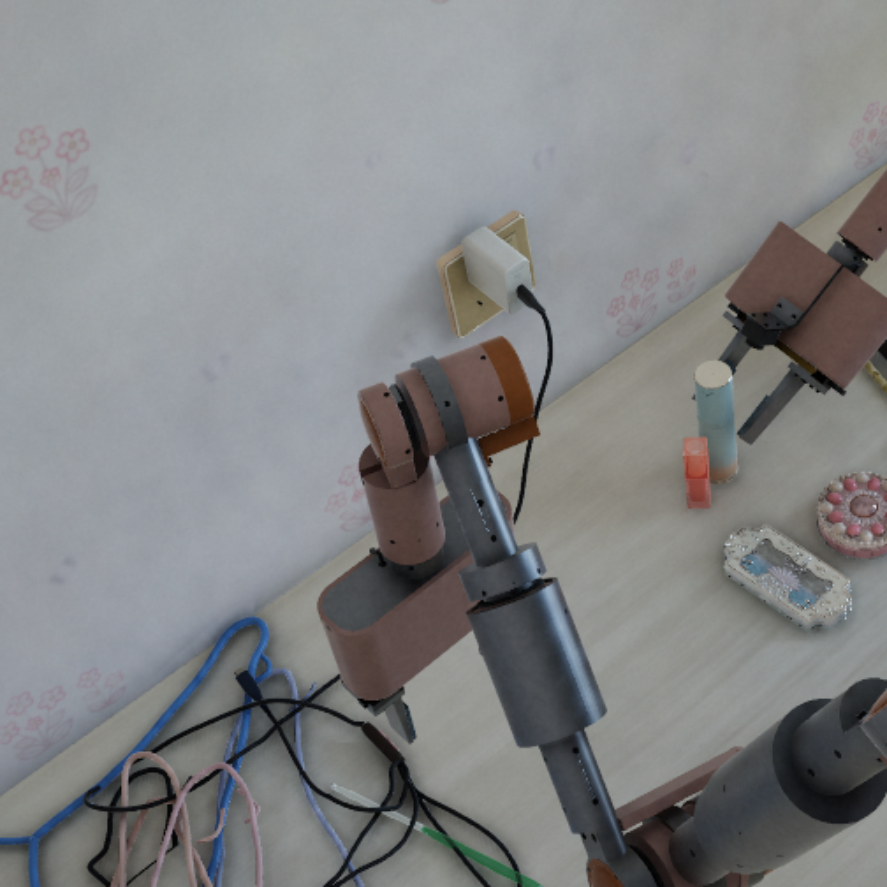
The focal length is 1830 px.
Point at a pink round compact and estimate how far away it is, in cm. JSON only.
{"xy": [849, 502], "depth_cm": 158.9}
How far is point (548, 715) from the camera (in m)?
1.096
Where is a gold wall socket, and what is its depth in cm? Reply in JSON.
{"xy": [451, 268], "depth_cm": 149.0}
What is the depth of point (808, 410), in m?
1.689
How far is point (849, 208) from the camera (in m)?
1.857
